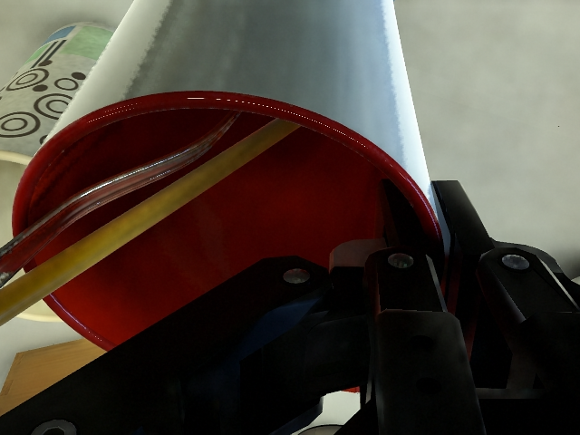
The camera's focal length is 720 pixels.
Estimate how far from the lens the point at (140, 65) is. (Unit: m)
~0.133 m.

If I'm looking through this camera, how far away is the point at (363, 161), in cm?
~20.8 cm.

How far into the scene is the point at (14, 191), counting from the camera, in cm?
~32.5 cm.

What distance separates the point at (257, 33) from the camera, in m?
~0.138 m.

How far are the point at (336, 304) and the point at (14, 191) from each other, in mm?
~244 mm.

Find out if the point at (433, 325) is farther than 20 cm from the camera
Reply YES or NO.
NO.

